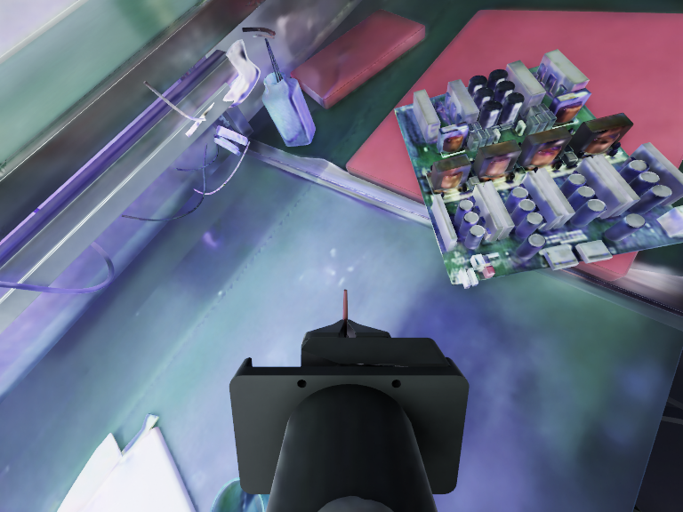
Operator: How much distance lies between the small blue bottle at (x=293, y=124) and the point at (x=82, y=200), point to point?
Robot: 14.8 inches
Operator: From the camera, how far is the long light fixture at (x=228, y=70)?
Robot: 10.0 inches
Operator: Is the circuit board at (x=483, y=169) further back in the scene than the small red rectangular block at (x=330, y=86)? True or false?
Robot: false
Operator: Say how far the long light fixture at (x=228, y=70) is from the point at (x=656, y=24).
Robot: 26.8 inches
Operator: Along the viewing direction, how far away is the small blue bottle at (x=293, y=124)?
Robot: 19.6 inches
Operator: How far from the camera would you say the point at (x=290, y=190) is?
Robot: 19.5 inches
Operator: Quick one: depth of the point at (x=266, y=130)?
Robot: 23.4 inches
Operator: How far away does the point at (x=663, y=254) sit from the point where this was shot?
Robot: 11.9 inches
